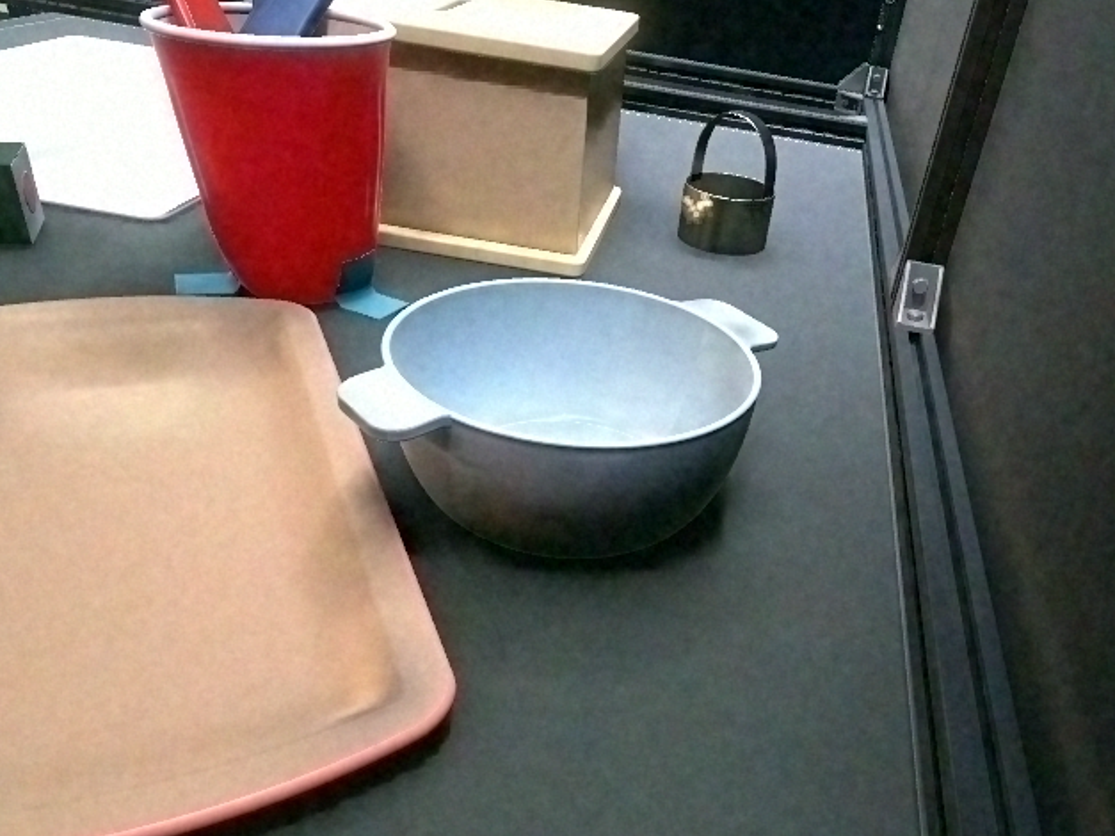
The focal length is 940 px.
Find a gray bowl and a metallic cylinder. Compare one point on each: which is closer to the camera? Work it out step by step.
Gray bowl: at (555, 388), depth ≈ 36.9 cm
Metallic cylinder: at (712, 216), depth ≈ 54.1 cm
Compare the depths: 36.9 < 54.1
Answer: gray bowl
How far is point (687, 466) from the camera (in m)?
0.277
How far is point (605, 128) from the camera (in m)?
0.524
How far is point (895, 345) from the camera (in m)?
0.432
